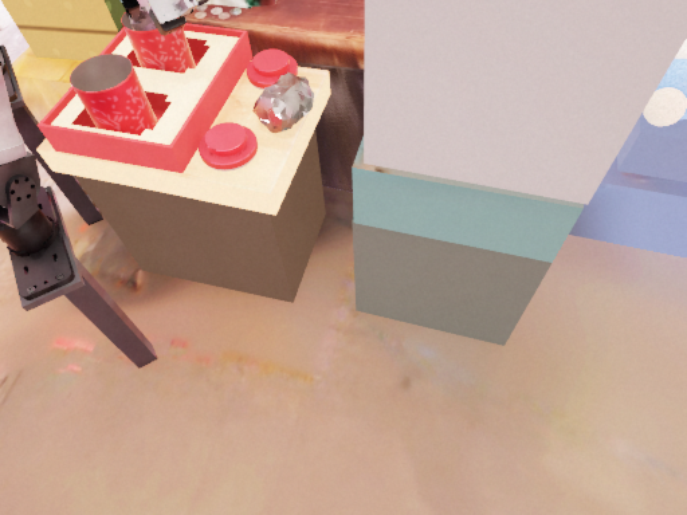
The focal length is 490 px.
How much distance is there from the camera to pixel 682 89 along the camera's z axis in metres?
0.910

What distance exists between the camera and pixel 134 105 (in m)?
0.785

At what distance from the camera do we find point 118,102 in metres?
0.762

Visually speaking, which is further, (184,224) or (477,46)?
(184,224)

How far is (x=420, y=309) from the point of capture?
1.043 m

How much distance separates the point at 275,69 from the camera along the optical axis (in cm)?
88.8

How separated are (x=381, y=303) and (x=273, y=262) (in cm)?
25.1

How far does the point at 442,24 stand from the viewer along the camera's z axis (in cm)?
52.8

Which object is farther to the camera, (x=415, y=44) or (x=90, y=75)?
(x=90, y=75)

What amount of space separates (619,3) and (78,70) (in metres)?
0.748

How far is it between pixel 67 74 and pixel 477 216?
97.2 cm

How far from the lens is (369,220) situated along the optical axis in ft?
2.730

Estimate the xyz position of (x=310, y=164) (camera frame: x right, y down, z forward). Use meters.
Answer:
(-0.071, -0.201, 1.066)

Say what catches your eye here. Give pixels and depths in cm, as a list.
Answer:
- red tin (113, 98): 75.4 cm
- dark grey box (467, 299): 96.0 cm
- teal carton (538, 215): 71.0 cm
- crumpled silver foil (279, 105): 79.6 cm
- red lid (226, 137): 79.3 cm

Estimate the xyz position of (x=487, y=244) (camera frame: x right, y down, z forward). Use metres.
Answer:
(0.233, -0.021, 0.798)

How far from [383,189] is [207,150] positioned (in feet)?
0.959

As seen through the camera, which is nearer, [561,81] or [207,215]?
[561,81]

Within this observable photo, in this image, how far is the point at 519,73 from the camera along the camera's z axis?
548mm
